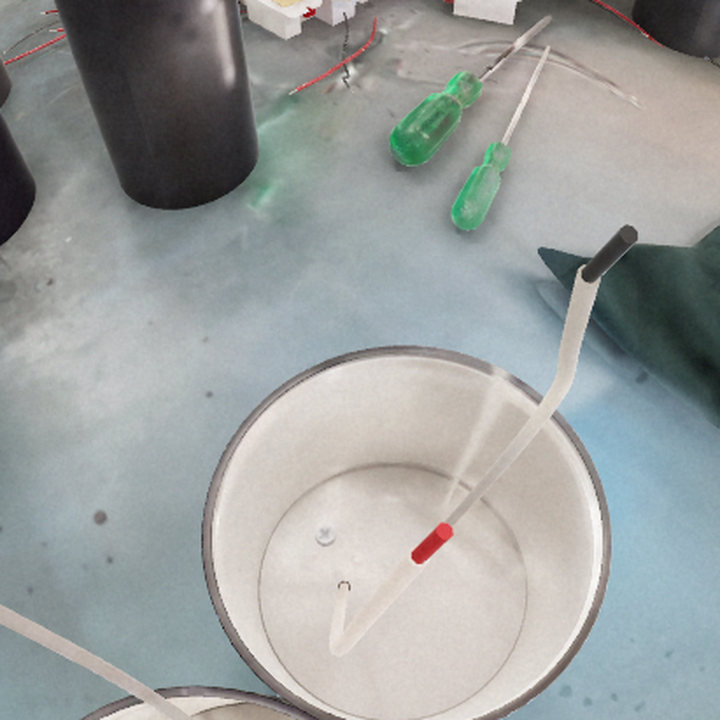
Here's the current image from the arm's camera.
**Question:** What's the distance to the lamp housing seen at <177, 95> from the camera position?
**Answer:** 0.354 m

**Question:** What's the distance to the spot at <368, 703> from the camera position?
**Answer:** 0.213 m

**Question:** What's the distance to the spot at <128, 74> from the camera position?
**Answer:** 0.334 m

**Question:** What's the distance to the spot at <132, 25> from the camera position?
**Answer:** 0.307 m

